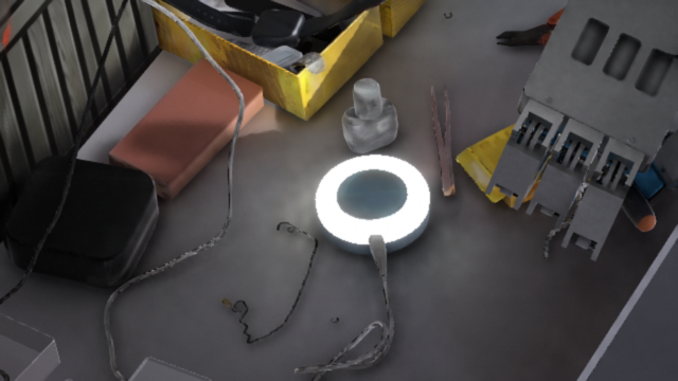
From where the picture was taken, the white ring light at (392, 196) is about 1.93 metres away.
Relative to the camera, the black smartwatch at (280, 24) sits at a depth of 2.06 metres.
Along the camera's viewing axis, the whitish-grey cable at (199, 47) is 1.82 metres out.
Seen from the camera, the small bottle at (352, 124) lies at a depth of 1.97 metres.
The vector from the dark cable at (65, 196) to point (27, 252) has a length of 0.07 metres.
